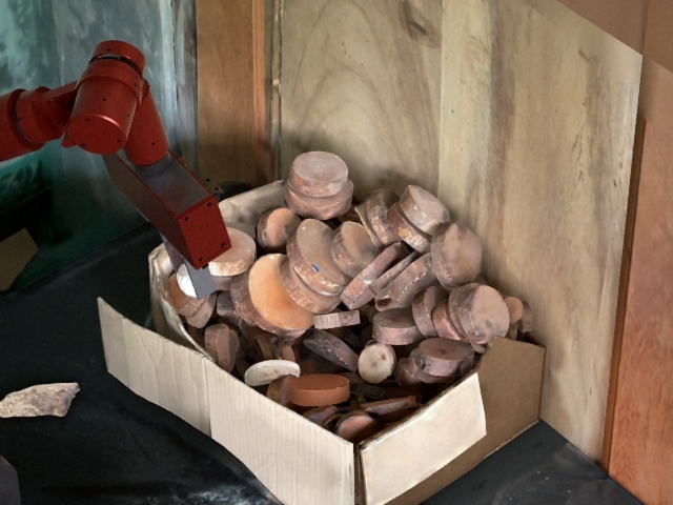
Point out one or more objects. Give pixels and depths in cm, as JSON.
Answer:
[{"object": "loose disc", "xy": [449, 265], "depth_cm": 241.0}, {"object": "small reddish brown disc", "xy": [329, 386], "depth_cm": 237.3}]

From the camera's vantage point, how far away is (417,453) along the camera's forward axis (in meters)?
2.336

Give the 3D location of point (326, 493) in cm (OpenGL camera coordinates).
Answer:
(-1.0, -24.1, -234.4)

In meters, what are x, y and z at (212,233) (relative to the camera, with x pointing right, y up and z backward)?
(-0.117, 0.018, -2.228)

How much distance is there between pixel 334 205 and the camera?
2.528 meters

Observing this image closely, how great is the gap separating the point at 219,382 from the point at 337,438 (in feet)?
0.510

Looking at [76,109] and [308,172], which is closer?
[76,109]

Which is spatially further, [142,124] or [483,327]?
[483,327]

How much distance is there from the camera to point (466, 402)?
2.359 m

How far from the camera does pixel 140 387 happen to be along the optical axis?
2488 millimetres

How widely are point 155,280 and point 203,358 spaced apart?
0.553 feet

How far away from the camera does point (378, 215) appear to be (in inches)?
96.49

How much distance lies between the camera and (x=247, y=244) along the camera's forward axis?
2.503 metres

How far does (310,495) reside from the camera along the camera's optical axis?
236.0 cm

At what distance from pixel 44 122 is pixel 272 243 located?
0.437 meters

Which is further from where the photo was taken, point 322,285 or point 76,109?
point 322,285

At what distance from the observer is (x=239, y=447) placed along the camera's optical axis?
2419 millimetres

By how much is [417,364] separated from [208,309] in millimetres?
249
